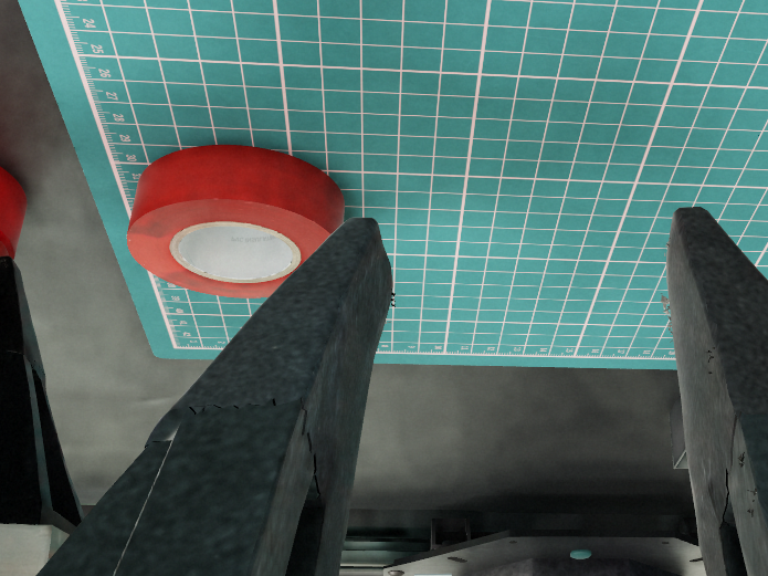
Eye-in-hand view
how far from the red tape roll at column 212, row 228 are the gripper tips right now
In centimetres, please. Roughly 25.0 centimetres.
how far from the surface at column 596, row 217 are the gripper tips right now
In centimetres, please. Roughly 23.9 centimetres.
